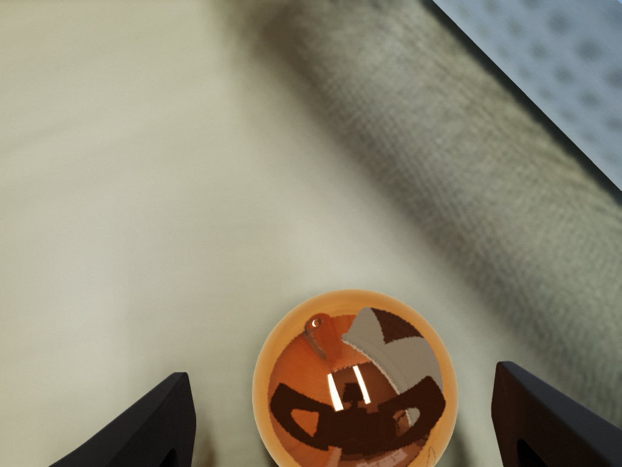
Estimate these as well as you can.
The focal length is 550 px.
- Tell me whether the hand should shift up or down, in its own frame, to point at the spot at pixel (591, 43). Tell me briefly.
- Move up.
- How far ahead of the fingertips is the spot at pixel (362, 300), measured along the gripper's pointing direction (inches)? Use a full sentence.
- The forward distance from the fingertips along the approach axis to the spot at pixel (362, 300) is 0.5 inches.
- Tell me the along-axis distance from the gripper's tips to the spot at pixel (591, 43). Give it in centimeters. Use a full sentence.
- Projected onto the approach axis, the distance from the fingertips to the spot at pixel (591, 43) comes to 2.2 centimeters.
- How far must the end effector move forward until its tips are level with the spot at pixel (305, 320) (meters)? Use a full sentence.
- The axial distance from the jaws to the spot at pixel (305, 320) is 0.009 meters.
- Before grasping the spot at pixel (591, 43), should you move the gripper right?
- yes
